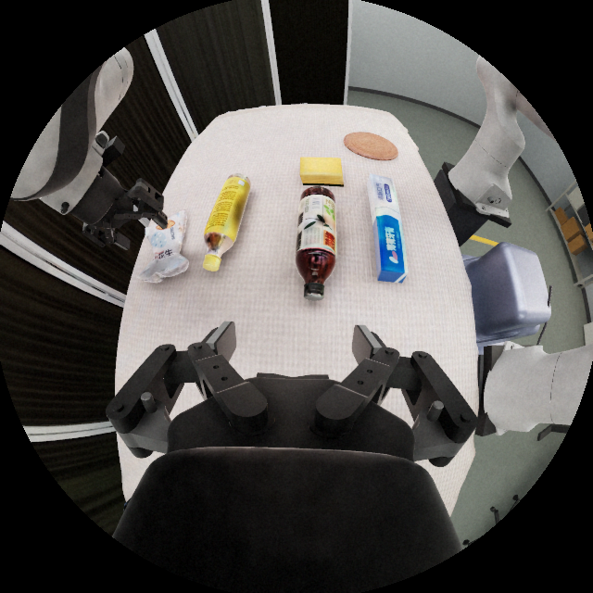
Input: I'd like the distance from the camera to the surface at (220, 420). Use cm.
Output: 5.6
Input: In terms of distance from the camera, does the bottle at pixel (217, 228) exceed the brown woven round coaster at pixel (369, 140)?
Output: no
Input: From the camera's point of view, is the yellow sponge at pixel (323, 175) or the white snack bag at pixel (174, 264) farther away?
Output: yellow sponge
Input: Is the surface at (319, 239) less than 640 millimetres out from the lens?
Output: yes
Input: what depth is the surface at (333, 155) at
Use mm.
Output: 432
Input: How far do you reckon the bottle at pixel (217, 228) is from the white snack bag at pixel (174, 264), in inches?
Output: 4.1
